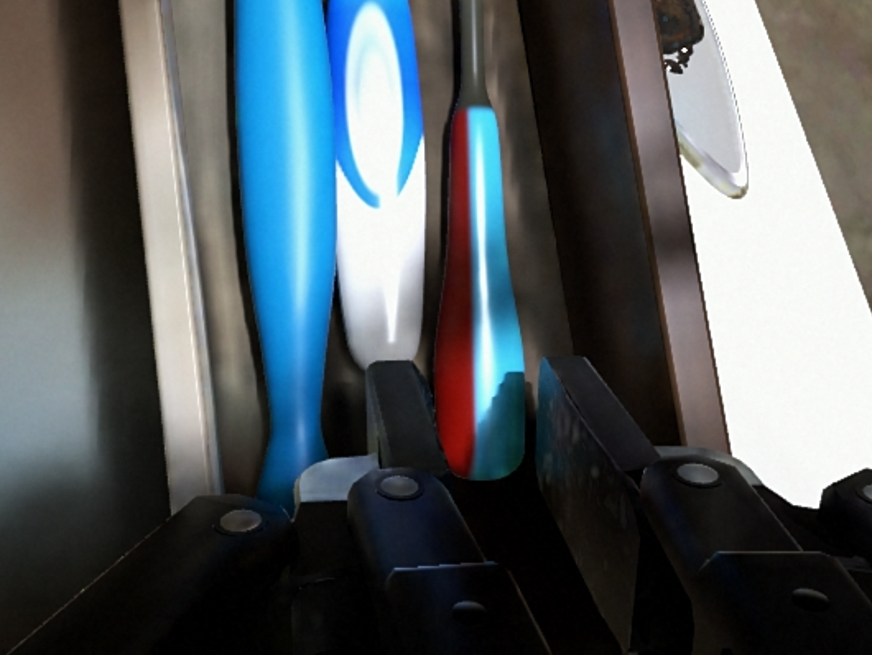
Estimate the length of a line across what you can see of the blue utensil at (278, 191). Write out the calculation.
Physical size ≈ 1.6 cm
Endpoints: (240, 193), (337, 188)
Size in pixels = √((337 - 240)² + (193 - 188)²) = 97 px
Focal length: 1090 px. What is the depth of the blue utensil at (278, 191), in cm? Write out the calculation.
Depth = focal length · physical size / size in pixels = 1090 · 1.6 / 97 = 18.0 cm
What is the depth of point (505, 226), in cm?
18.5
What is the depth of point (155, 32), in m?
0.155
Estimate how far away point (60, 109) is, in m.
0.197
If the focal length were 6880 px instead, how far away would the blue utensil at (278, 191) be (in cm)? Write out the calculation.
Depth = focal length · physical size / size in pixels = 6880 · 1.6 / 97 = 113.5 cm
